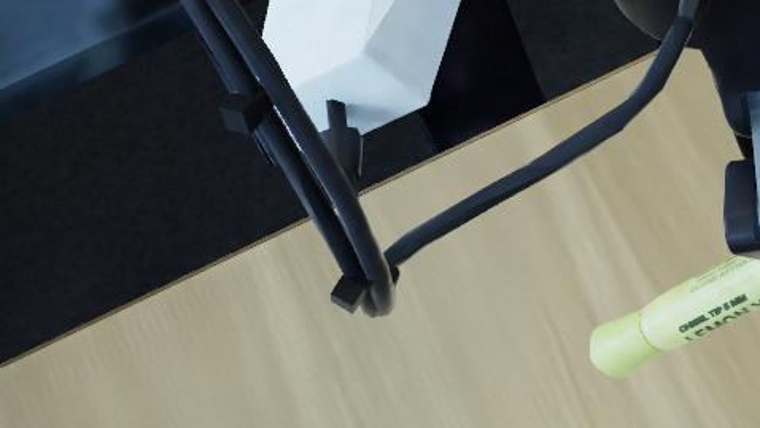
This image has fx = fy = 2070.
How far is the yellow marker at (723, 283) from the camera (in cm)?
61.7
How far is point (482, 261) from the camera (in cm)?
89.2
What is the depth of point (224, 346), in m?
0.898
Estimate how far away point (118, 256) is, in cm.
193.3
